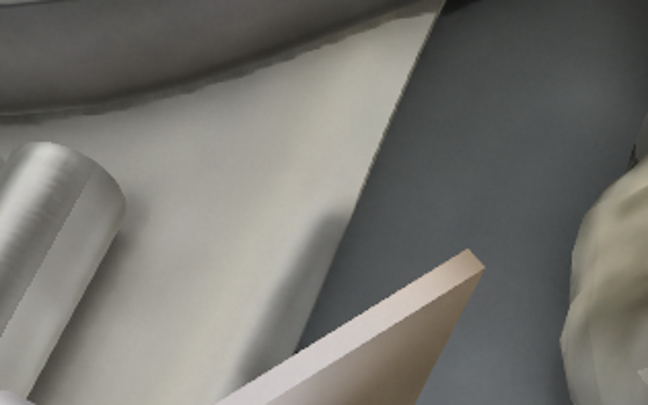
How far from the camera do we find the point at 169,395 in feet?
1.254

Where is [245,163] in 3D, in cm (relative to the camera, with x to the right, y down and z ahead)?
(-0.9, -0.5, 40.5)

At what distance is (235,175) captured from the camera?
15.91 inches

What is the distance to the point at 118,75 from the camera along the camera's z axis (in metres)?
0.410

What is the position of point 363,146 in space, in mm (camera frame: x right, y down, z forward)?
(5, -6, 406)

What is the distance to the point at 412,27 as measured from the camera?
0.419m

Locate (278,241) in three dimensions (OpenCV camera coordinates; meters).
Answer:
(-0.005, 0.004, 0.396)

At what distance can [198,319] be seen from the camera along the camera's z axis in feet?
1.277

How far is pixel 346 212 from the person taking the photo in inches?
15.74

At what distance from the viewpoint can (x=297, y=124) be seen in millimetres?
408

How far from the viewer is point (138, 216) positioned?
402 mm

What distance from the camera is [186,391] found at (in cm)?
38.2
